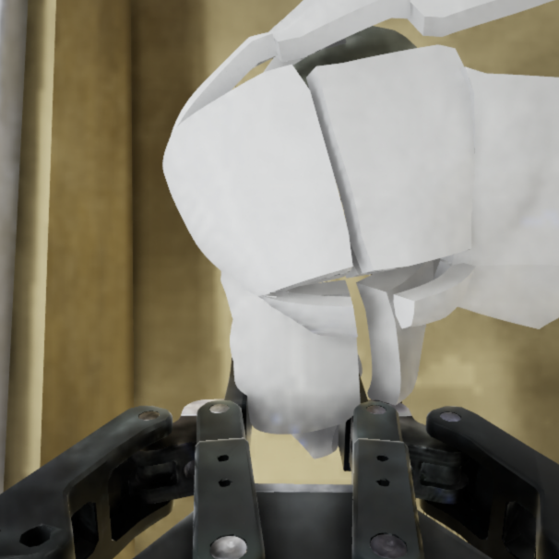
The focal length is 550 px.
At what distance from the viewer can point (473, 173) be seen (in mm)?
153

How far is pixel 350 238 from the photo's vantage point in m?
0.146

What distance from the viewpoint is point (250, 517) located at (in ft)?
0.325

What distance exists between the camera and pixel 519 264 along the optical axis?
181 mm

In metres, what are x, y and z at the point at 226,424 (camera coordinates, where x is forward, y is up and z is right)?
(0.140, -0.037, -0.013)

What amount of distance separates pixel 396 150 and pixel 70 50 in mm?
182

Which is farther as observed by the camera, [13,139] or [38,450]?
[13,139]

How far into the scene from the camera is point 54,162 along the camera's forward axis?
0.227m

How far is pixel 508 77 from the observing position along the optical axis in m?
0.150

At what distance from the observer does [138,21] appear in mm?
355

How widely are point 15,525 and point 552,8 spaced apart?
0.378m

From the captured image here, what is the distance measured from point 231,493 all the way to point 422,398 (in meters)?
0.196

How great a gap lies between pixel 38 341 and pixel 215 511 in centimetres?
13.1

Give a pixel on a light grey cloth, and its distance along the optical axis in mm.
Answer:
[456,236], 154 mm

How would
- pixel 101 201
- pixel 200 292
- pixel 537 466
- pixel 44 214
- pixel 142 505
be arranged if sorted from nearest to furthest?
pixel 537 466, pixel 142 505, pixel 44 214, pixel 101 201, pixel 200 292

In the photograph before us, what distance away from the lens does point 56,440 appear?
207 millimetres

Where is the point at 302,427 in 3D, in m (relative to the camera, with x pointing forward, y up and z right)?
(0.156, -0.042, 0.006)

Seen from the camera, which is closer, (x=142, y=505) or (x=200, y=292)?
(x=142, y=505)
